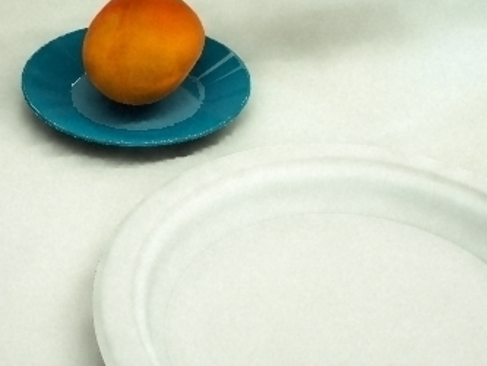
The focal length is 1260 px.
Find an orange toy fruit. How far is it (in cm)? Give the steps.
Position in the image: (152, 47)
Opposite edges: (98, 89), (184, 3)
Apparent span = √((184 - 98)² + (89 - 3)²) = 122 px
True span ≈ 5.1 cm
Depth = focal length · true span / apparent span = 1260 · 5.1 / 122 = 52.7 cm
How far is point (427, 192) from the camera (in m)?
0.480
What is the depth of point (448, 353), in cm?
41.9
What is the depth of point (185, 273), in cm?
44.5
